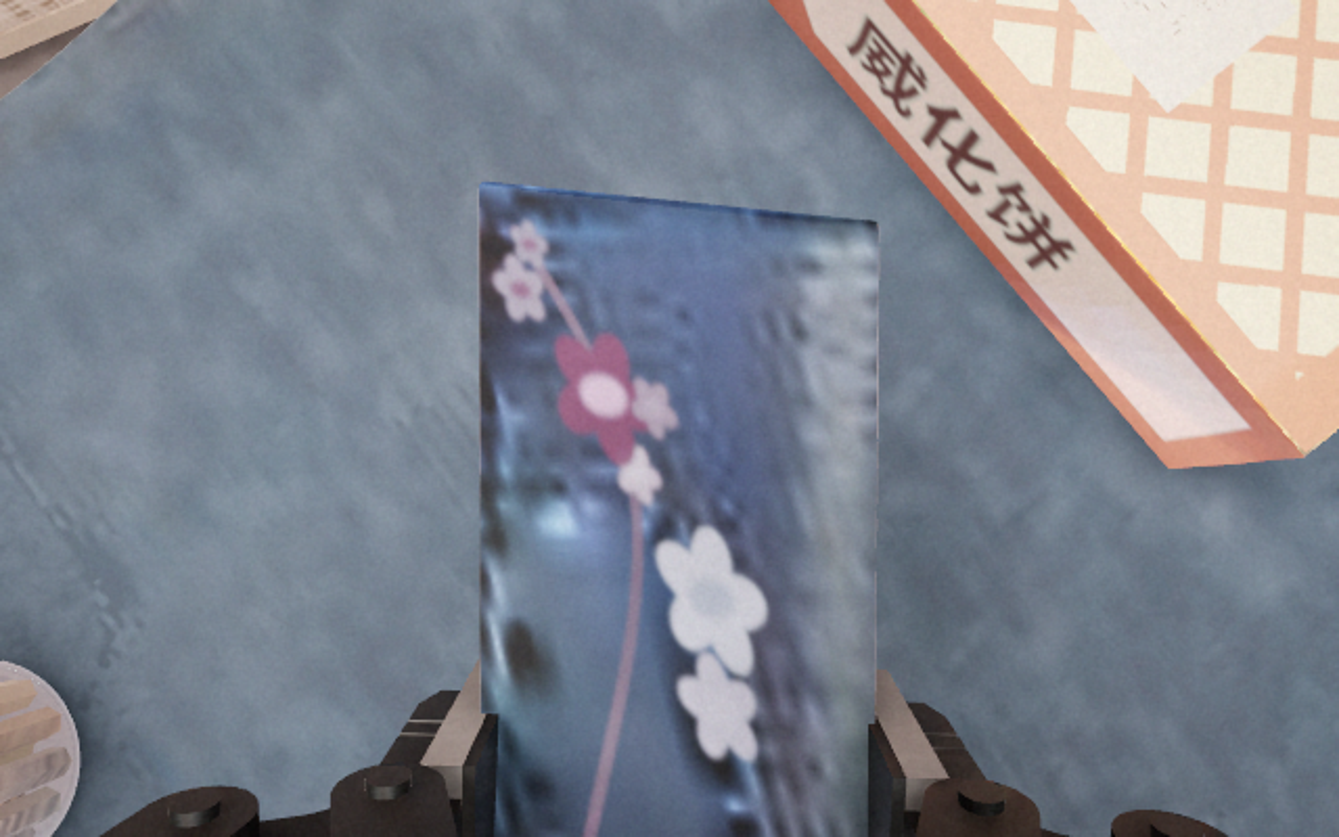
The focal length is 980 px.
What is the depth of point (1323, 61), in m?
0.204
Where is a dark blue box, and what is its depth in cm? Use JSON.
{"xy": [620, 333], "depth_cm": 13.2}
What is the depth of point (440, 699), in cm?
14.2
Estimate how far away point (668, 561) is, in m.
0.129
